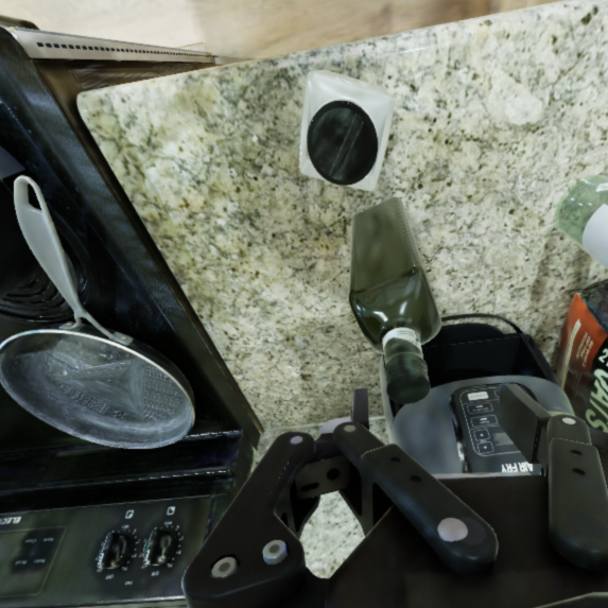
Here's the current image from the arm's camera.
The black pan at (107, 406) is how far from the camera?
656 millimetres

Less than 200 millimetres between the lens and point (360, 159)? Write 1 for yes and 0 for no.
0

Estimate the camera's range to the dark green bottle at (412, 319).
258 millimetres

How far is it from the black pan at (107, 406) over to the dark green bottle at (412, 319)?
613 millimetres

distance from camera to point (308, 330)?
581 millimetres

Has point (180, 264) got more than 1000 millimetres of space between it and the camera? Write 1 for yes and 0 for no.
0

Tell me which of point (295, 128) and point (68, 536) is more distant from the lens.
point (68, 536)

